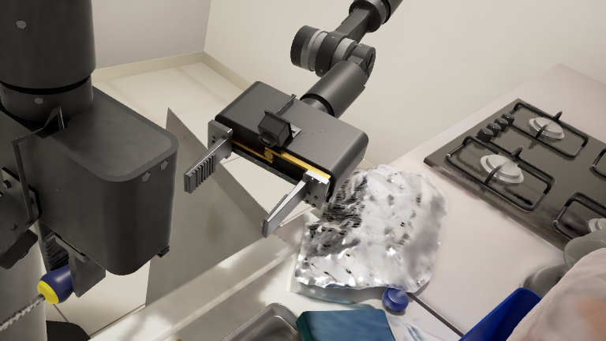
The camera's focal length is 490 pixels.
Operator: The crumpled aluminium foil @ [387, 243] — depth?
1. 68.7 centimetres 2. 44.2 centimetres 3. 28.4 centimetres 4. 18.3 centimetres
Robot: 1
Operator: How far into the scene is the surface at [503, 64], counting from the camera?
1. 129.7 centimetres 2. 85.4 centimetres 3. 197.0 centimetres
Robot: 3
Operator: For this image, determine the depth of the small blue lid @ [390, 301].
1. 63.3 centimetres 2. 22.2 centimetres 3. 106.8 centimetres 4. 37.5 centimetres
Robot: 1
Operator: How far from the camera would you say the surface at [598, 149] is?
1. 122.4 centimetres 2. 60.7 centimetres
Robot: 1
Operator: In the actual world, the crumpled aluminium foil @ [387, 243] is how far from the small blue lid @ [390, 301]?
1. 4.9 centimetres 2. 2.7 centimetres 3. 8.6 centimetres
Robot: 3
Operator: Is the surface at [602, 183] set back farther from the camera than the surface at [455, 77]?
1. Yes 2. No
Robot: 2
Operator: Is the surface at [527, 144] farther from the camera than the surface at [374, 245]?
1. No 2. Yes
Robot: 2
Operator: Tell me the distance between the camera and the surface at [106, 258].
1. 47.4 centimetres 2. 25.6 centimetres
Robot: 2
